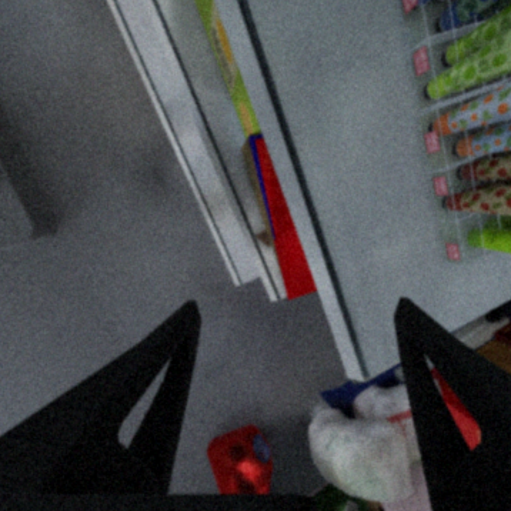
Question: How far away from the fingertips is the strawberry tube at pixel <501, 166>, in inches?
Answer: 14.2

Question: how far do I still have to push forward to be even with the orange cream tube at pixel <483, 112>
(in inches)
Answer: 10.3

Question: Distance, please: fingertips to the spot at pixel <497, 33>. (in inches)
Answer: 15.0

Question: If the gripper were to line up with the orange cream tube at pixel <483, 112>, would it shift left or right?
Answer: right

